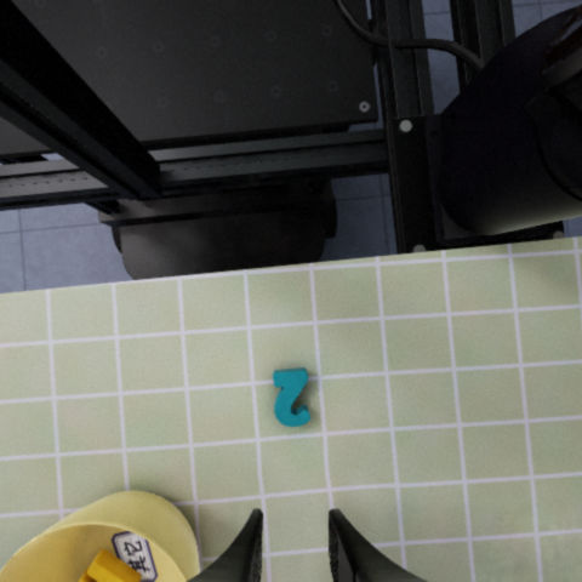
**Question:** Is 200 millimeters more than the distance from the fingertips to the surface at (477, 44)? (yes/no)
**Answer:** no

**Question:** Is the surface at (205, 74) less than 700 millimeters from where the fingers end? (yes/no)
**Answer:** yes

**Question:** Is the gripper to the left of the surface at (426, 67) in the image? (yes/no)
**Answer:** yes

**Question:** Robot, how far forward along the approach axis is the surface at (426, 67) from your fingertips?
**Answer:** 57 millimeters

**Question:** In the gripper's frame of reference, is the surface at (426, 67) up or down from the jaws' axis, and how much?
**Answer:** 306 millimeters up

